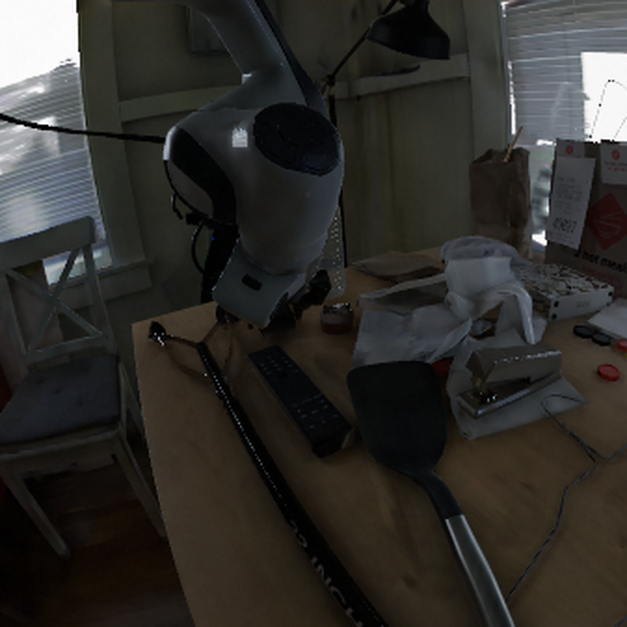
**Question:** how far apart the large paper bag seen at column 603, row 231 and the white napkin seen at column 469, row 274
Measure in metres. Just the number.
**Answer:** 0.312

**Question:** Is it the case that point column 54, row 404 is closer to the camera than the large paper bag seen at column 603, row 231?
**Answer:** No.

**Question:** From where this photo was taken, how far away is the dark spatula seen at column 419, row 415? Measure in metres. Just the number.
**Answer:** 0.347

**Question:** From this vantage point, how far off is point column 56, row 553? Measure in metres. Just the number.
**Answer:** 0.893

